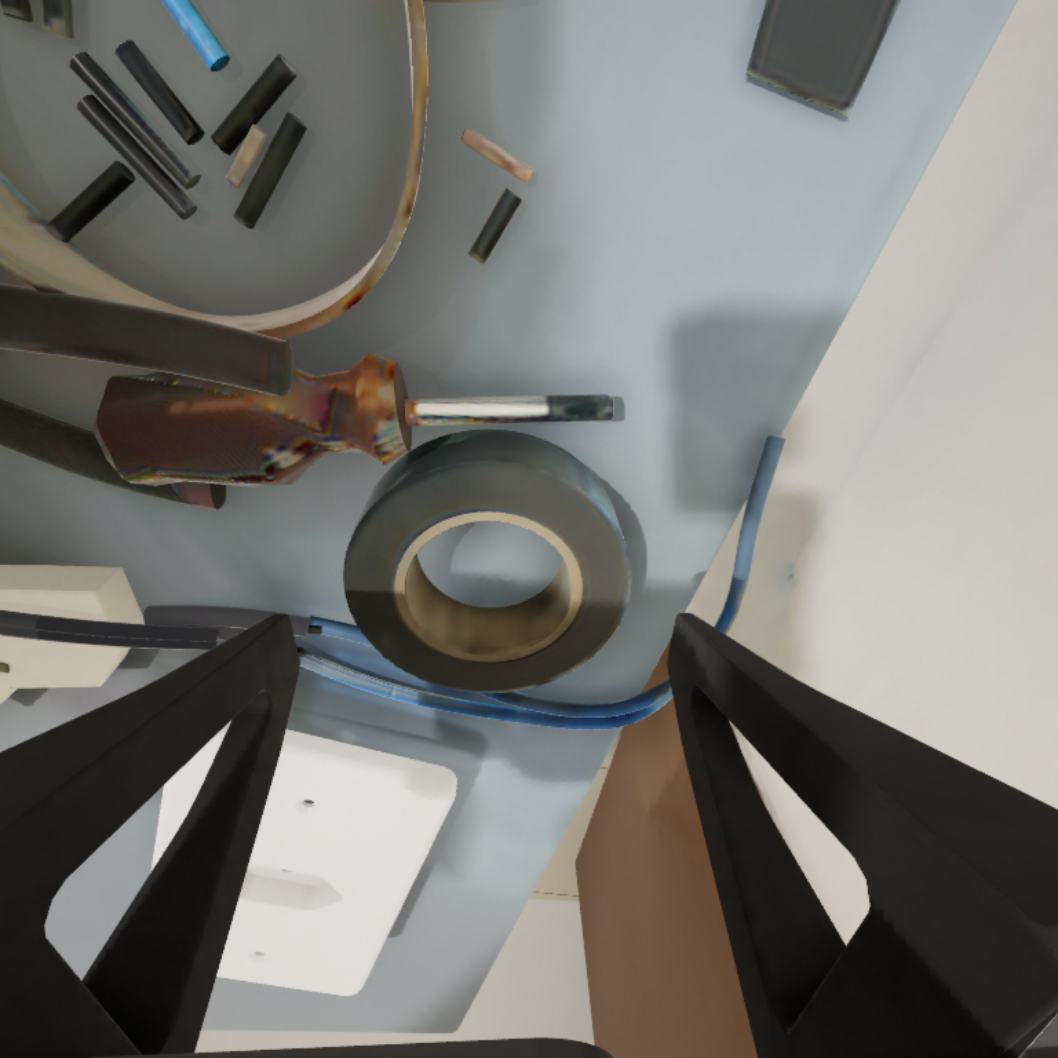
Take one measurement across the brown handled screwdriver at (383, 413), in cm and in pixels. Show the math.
Real size ≈ 9.5 cm
Edge pixels: (96, 438), (611, 394)
Apparent size = √((611 − 96)² + (438 − 394)²) = 517 px
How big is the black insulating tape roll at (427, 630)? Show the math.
Real size ≈ 6.3 cm
Edge pixels: (365, 508), (621, 620)
Apparent size = √((621 − 365)² + (620 − 508)²) = 279 px
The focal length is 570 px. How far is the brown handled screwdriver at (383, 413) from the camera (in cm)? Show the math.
Depth = focal length × real size / apparent size = 570 × 9.5 / 517 = 10.5 cm
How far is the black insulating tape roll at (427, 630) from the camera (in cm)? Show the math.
Depth = focal length × real size / apparent size = 570 × 6.3 / 279 = 12.9 cm
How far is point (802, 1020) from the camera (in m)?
0.072
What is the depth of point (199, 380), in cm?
10.1
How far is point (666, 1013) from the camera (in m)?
0.878
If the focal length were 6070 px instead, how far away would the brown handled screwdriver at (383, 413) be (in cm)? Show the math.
Depth = focal length × real size / apparent size = 6070 × 9.5 / 517 = 111.5 cm
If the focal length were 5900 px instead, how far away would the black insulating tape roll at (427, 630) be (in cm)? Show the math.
Depth = focal length × real size / apparent size = 5900 × 6.3 / 279 = 133.2 cm
